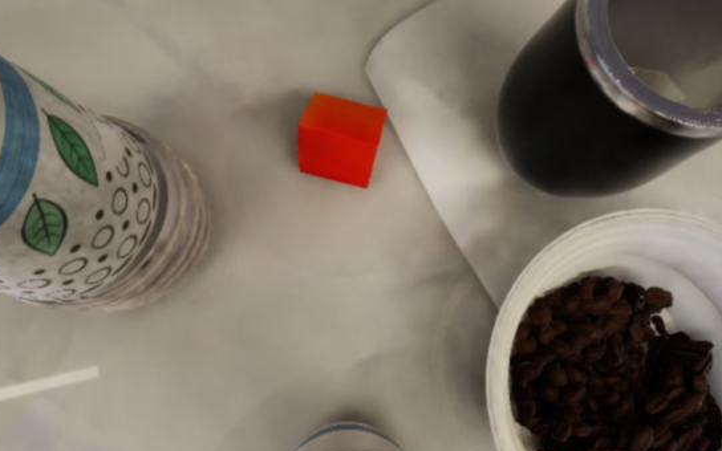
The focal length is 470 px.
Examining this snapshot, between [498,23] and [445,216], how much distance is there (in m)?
0.124

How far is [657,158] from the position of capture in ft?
0.596

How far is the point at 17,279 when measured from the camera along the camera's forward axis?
0.158m

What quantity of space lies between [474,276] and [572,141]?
97 mm

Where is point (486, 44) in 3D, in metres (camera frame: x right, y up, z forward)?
(0.075, 0.108, 0.284)

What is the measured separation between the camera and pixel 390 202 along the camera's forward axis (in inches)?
10.58

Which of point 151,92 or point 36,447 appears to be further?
point 151,92

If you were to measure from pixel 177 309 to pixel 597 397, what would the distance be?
0.225 metres

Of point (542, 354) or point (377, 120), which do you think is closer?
point (542, 354)

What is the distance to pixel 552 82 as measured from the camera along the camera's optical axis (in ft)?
0.614

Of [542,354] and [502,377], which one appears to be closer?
[502,377]

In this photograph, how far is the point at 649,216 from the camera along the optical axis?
0.694ft

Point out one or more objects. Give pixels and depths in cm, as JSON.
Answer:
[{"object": "red block", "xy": [332, 137], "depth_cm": 23.4}, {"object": "black tumbler", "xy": [625, 143], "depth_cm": 17.7}]

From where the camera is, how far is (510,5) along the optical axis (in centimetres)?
28.9

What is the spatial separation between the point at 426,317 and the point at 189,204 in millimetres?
136

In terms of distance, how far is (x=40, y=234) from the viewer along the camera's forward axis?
0.464 feet

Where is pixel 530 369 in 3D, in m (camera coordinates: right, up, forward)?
(0.079, -0.067, 0.218)

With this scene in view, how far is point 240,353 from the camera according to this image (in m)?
0.250
